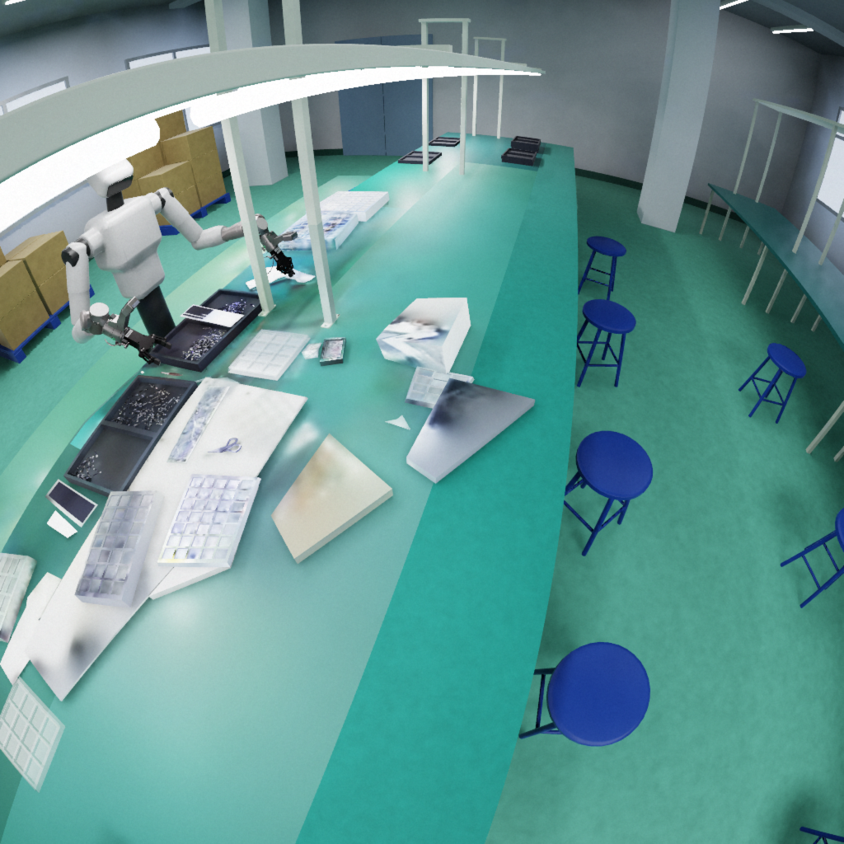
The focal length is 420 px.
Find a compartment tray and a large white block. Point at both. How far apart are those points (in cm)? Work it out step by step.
Compartment tray: at (110, 579), depth ≈ 78.0 cm
Large white block: at (442, 321), depth ≈ 132.2 cm
Difference across the image ≈ 107.3 cm
Depth difference = 132.2 - 78.0 = 54.2 cm
Total distance = √(difference across the image² + depth difference²) = √(107.3² + 54.2²) = 120.2 cm
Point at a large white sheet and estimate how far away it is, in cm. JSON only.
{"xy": [63, 620], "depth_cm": 72.1}
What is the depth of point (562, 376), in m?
1.32
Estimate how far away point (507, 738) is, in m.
0.65
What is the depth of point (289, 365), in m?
1.37
